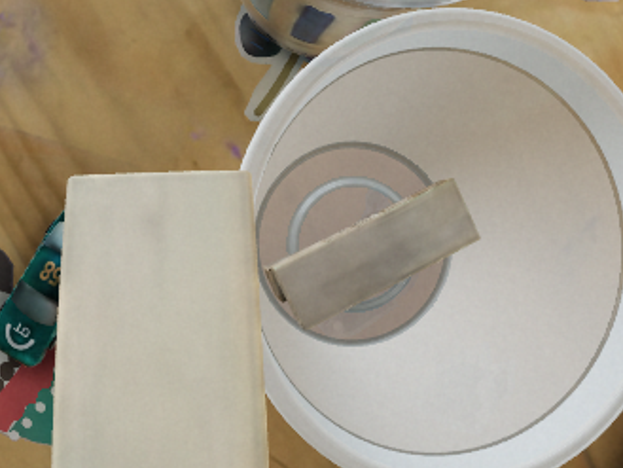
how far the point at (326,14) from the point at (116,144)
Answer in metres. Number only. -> 0.113
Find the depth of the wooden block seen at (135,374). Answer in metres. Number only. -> 0.076
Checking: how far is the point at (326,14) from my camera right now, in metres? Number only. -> 0.211
